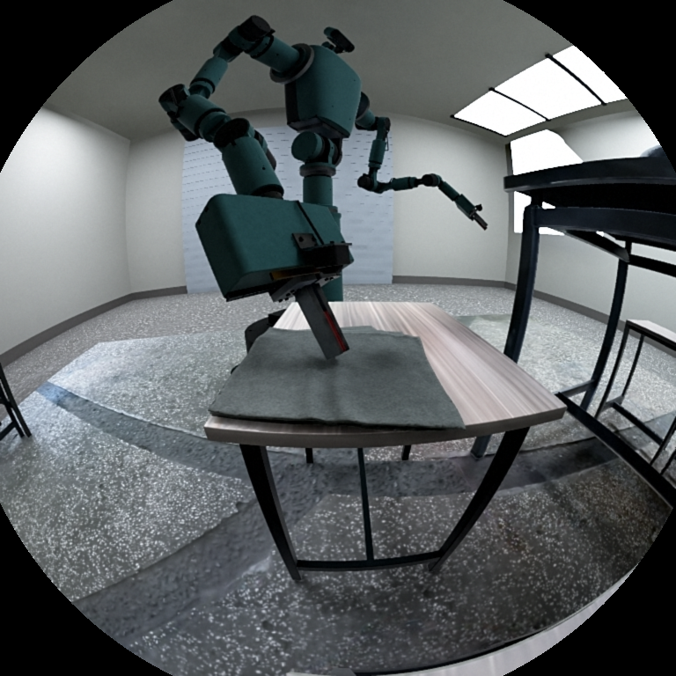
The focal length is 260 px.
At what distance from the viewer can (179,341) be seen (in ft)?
5.051

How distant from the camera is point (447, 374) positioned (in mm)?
238

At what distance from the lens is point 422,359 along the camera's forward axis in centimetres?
25.8

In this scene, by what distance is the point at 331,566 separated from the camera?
12.32 inches

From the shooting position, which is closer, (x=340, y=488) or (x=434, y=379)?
(x=434, y=379)

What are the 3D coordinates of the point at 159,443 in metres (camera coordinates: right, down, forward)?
(-0.591, 0.349, 0.669)

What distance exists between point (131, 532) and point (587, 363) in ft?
7.395

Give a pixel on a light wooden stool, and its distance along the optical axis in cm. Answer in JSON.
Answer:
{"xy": [468, 375], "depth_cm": 23.4}

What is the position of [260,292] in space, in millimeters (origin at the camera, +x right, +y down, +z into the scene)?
(-66, -38, 210)

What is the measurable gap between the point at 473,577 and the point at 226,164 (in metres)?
0.773

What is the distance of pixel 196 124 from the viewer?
251 mm

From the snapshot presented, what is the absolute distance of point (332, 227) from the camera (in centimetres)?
26.5

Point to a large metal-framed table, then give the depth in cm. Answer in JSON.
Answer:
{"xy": [575, 196], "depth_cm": 34.3}

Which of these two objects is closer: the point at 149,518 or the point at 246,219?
the point at 246,219

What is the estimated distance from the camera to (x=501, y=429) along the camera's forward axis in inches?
6.61

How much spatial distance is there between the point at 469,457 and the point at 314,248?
0.724 meters

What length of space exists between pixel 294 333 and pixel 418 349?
6.06 inches

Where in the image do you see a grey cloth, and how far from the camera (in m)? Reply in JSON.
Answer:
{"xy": [294, 378], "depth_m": 0.214}

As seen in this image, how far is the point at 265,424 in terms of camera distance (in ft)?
0.561
